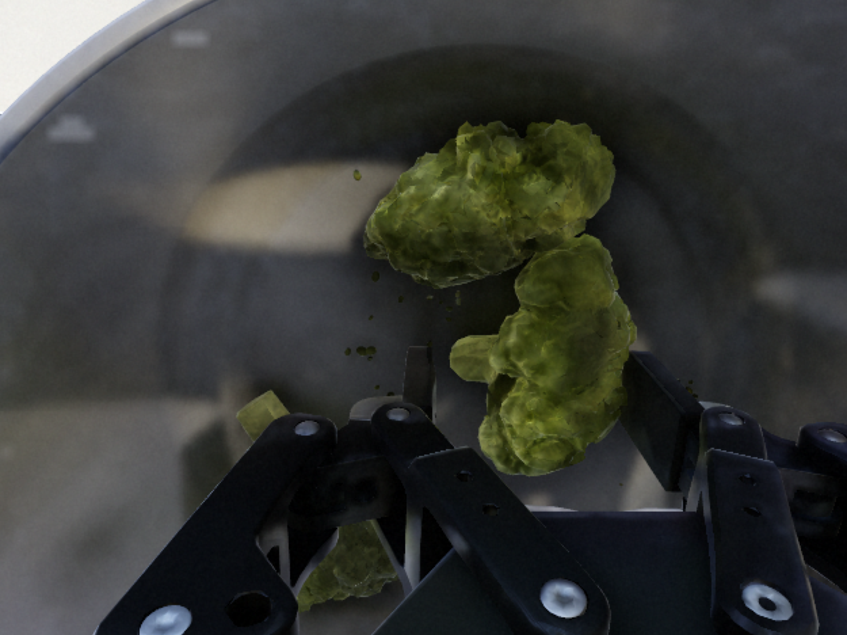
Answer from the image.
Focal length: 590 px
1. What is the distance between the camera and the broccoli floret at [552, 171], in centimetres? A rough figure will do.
The depth is 14 centimetres.
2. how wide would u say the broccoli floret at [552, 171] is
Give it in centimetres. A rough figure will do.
About 4 centimetres across.
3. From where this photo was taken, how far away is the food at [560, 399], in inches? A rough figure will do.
I'd say 6 inches.
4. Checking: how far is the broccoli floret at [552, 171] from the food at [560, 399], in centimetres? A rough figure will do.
Looks like 6 centimetres.
